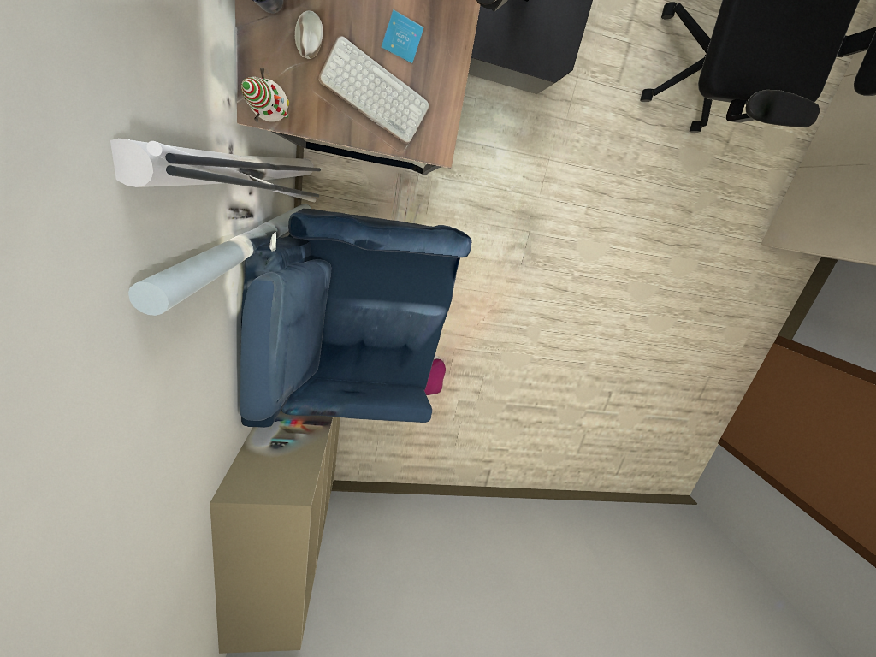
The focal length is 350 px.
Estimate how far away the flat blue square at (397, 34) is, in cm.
92.0
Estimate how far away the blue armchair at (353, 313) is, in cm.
149.1
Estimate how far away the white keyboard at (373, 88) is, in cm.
94.3
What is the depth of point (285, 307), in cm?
117.0
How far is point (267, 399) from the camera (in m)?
1.259
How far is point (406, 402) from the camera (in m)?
1.642
